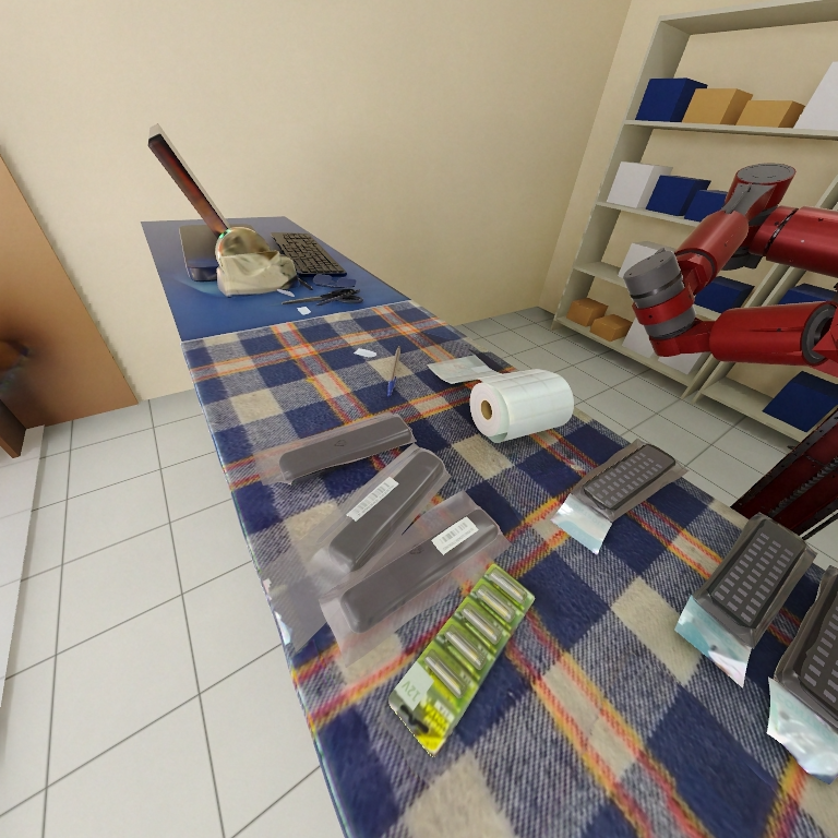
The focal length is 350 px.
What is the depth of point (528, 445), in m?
0.497
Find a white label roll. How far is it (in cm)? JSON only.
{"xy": [498, 410], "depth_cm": 45.6}
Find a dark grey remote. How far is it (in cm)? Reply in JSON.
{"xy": [311, 457], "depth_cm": 41.5}
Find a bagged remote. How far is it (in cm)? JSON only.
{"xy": [358, 601], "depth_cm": 29.7}
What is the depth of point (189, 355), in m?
0.606
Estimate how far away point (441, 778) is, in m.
0.235
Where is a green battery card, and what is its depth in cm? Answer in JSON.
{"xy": [456, 651], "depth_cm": 29.1}
